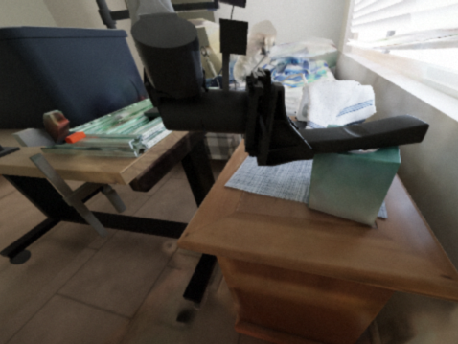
End to end, the dark grey bar located at (x=332, y=144) spans about 17 cm.
The teal tissue box sits 28 cm from the camera.
From where the picture was taken, the dark grey bar located at (x=332, y=144) is about 27 cm away.
